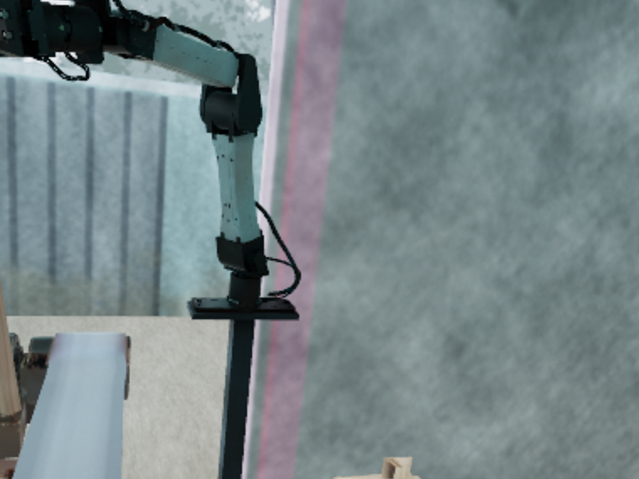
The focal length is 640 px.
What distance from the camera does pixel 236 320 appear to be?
4.112ft

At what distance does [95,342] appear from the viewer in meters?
0.991

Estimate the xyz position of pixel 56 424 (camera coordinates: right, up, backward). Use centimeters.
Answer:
(-30.5, -21.5, -73.8)

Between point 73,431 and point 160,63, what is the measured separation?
542mm

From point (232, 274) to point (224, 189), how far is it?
17.2 cm

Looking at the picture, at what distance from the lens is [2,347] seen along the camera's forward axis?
81.4 cm

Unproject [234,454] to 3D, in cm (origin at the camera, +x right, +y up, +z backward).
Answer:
(-17.8, -45.1, -131.1)

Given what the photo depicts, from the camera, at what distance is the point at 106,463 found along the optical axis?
0.659 m

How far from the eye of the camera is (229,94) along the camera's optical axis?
112.6 centimetres

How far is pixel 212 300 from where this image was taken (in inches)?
50.20

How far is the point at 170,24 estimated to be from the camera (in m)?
0.991

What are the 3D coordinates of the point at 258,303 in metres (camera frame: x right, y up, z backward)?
(-0.119, -0.127, -1.253)

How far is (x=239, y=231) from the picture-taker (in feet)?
3.888

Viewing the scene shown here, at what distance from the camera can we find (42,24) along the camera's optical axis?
786 millimetres
